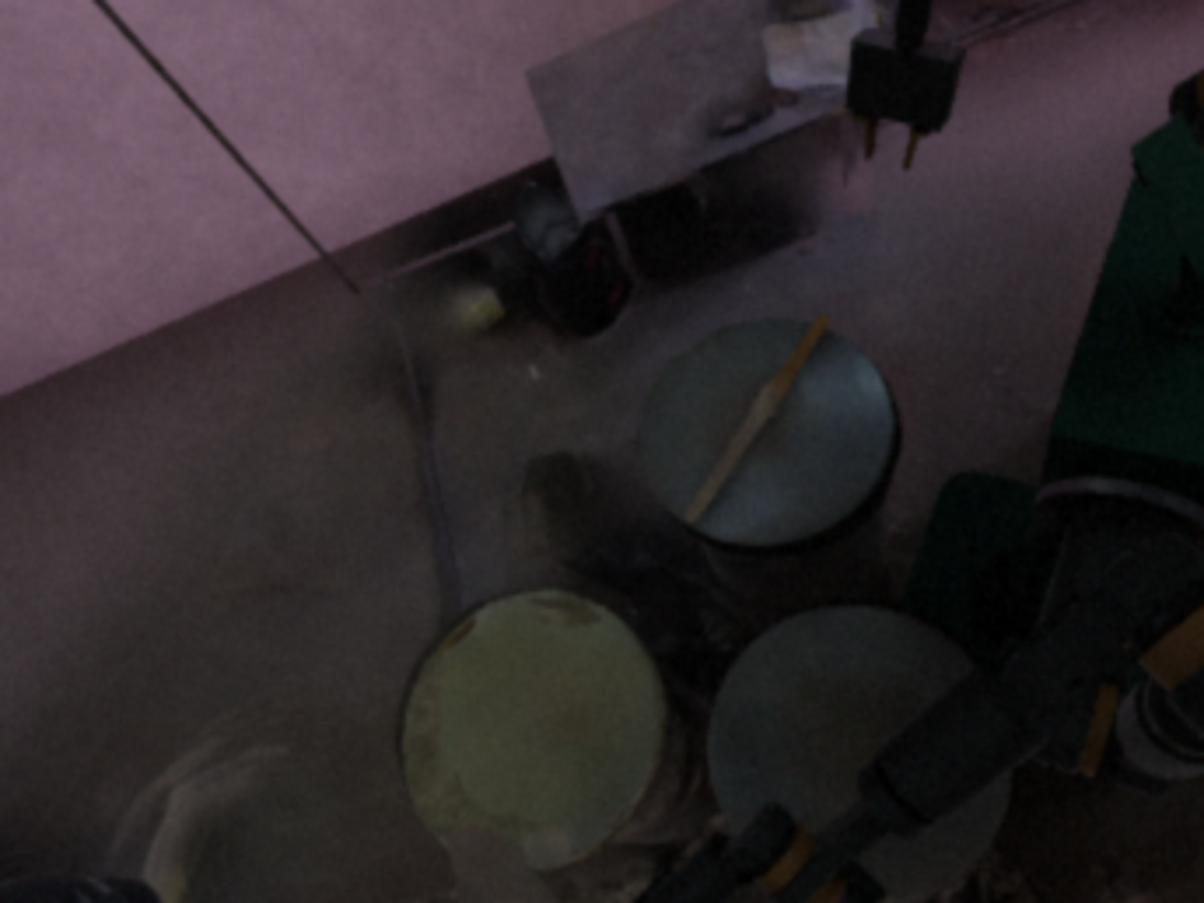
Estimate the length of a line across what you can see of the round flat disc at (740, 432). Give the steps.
Actual size ≈ 40.7 cm
Edges: (637, 432), (896, 432)
Apparent size = 896 - 637 = 259 px
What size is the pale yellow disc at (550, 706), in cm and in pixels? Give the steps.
Actual size ≈ 33.7 cm
Edges: (494, 815), (602, 609)
Apparent size = √((602 - 494)² + (815 - 609)²) = 233 px
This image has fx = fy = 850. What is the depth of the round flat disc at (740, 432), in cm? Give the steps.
Distance from the camera = focal length × actual size / apparent size = 850 × 40.7 / 259 = 133.6 cm
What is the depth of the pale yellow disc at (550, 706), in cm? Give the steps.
Distance from the camera = focal length × actual size / apparent size = 850 × 33.7 / 233 = 122.9 cm
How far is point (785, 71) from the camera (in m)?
1.988
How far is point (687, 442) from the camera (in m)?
1.369
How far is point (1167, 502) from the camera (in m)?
0.773
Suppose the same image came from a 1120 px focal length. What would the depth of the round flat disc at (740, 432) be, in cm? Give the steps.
Distance from the camera = focal length × actual size / apparent size = 1120 × 40.7 / 259 = 176.0 cm
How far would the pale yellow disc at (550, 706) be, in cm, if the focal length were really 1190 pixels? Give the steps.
Distance from the camera = focal length × actual size / apparent size = 1190 × 33.7 / 233 = 172.1 cm
